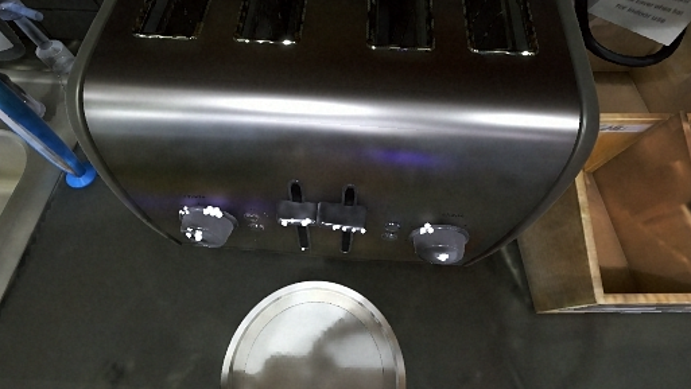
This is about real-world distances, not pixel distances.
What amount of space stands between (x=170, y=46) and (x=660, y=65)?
20.32 inches

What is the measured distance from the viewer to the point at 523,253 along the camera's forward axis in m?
0.35

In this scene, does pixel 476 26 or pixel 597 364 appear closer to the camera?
pixel 476 26

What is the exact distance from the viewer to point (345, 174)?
20.3cm

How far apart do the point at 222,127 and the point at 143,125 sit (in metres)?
0.04

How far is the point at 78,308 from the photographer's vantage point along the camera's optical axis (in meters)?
0.32

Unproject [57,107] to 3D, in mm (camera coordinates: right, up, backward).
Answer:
(-357, 110, -411)

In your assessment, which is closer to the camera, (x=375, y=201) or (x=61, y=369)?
(x=375, y=201)

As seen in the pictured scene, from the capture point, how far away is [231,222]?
0.25 meters

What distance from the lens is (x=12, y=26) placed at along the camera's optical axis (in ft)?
1.44

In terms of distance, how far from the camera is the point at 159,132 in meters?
0.18

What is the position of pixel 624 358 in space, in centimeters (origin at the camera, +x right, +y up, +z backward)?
(24.5, -14.3, -32.3)

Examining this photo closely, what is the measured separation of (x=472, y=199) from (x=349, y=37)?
0.12m

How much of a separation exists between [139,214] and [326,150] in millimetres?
155

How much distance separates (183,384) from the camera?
0.991ft

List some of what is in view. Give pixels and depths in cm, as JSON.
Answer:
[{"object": "clear bottle", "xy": [47, 51], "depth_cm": 26.4}]

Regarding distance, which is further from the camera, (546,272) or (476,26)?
(546,272)

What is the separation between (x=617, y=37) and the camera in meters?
0.40
